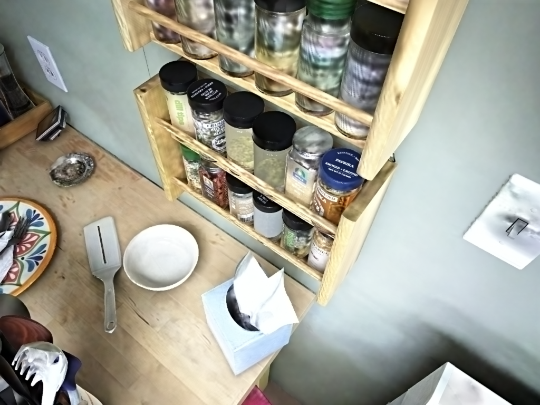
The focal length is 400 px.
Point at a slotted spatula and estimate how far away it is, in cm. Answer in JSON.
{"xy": [109, 231], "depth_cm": 86.9}
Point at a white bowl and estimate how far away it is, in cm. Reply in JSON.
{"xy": [152, 268], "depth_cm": 81.8}
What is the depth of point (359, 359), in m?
0.900
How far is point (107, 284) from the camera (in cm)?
76.2
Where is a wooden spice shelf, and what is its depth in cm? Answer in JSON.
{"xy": [164, 159], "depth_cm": 61.3}
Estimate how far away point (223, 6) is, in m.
0.361
